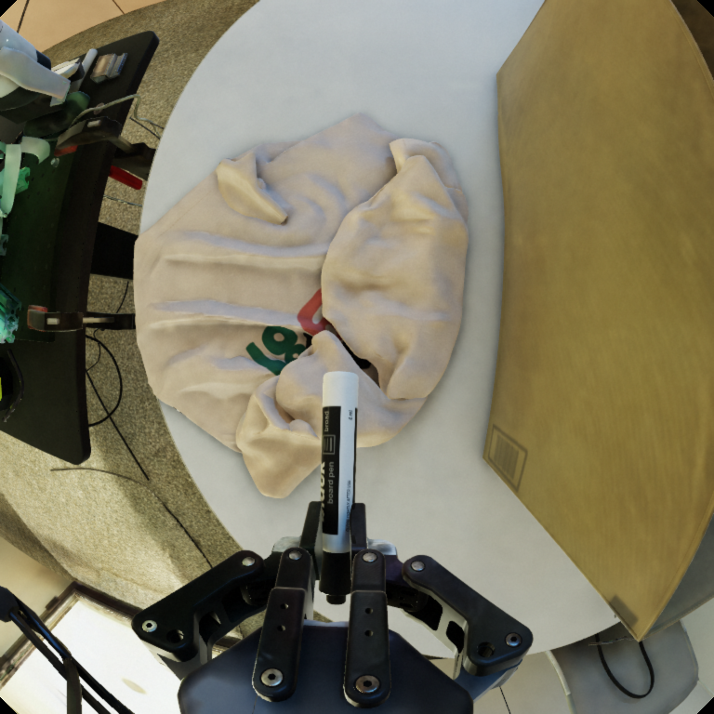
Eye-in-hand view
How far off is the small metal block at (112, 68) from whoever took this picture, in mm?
I'd say 254 mm.

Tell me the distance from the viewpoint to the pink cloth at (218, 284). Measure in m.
Around 0.314 m.

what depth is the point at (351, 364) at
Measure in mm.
About 285 mm.

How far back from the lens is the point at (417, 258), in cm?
Its depth is about 28.8 cm.

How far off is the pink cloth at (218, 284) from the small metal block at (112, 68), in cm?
About 38.1 cm.

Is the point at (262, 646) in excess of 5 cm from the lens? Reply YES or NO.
YES.

